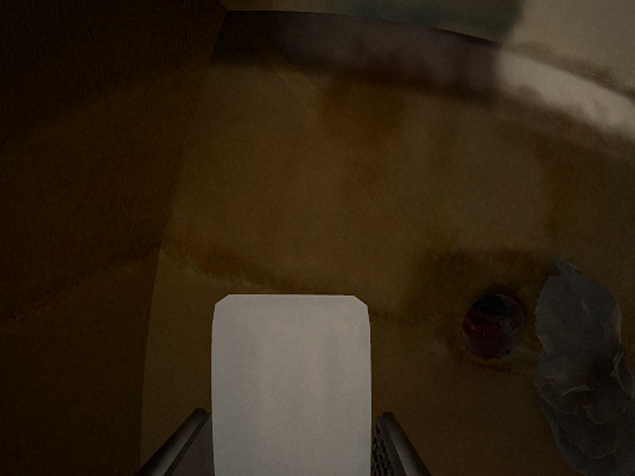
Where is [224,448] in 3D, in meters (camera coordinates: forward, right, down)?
(0.087, -0.027, 0.061)

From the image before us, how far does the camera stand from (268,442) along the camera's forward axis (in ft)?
0.27

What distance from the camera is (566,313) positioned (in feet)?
0.38

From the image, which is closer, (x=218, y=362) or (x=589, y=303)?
(x=218, y=362)

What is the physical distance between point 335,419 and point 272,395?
0.060 feet

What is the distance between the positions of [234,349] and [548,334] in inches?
4.50

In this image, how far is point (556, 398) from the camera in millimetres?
115

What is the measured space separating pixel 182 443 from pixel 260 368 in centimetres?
3.7

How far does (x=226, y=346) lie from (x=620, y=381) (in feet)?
0.48

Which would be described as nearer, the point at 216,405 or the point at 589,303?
the point at 216,405

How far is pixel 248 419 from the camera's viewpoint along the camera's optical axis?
8.4 centimetres

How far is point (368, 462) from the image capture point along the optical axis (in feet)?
0.31

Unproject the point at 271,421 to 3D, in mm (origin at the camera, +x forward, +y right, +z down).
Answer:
(82, -12, 48)

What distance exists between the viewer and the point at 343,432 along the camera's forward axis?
0.283 feet

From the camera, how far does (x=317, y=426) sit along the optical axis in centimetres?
8.3

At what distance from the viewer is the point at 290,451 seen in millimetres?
81
